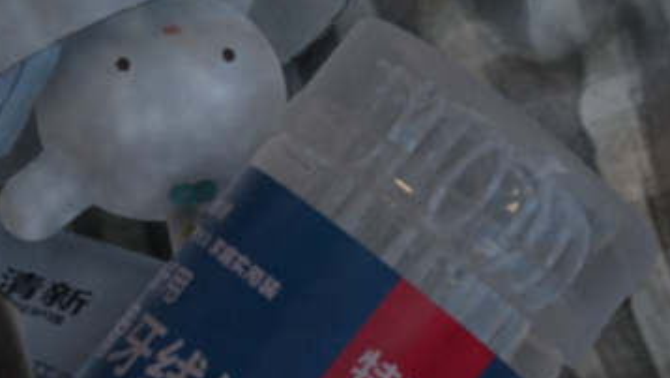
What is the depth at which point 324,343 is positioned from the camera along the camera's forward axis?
1.499ft

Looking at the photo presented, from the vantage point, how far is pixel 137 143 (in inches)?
19.76

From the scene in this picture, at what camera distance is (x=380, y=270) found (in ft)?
1.502

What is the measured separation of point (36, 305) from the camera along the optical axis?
0.514 metres

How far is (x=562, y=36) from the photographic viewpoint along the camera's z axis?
53.6cm

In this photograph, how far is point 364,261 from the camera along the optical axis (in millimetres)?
458

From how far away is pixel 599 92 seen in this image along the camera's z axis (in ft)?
1.728

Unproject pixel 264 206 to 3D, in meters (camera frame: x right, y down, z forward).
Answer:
(-0.011, 0.003, 0.469)

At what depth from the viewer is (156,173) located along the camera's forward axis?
0.505m

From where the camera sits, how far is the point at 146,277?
20.52 inches
